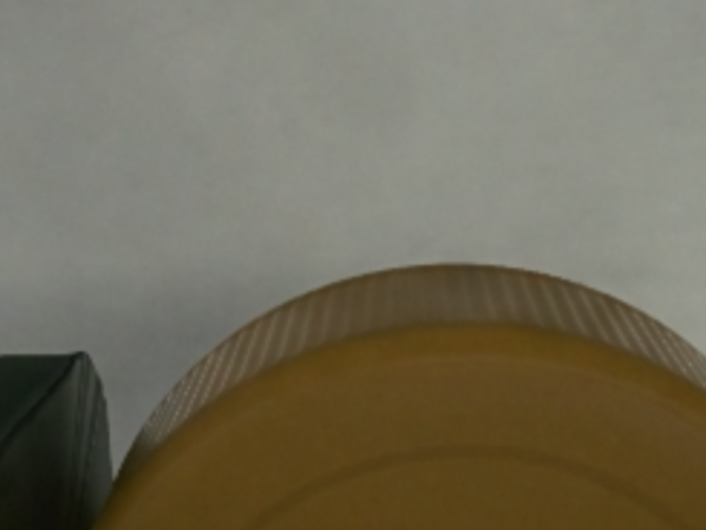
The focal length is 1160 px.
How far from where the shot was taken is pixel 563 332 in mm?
50

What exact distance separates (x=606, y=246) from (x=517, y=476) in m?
0.15

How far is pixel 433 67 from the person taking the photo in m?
0.19

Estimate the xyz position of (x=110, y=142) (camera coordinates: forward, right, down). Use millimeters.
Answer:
(191, -39, -20)

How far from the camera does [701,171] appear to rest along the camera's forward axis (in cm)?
19.1

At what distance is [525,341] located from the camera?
0.161ft

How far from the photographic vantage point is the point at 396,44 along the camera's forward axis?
187 millimetres

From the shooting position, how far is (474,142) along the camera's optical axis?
0.625ft

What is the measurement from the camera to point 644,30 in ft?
0.61

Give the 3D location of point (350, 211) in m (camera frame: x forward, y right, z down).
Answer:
(0.194, 0.000, -0.009)

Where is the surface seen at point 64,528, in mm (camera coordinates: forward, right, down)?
(56, -14, 13)

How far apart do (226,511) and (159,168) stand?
0.480 ft

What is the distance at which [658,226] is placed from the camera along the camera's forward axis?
194 mm

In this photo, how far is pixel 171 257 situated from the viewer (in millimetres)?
196
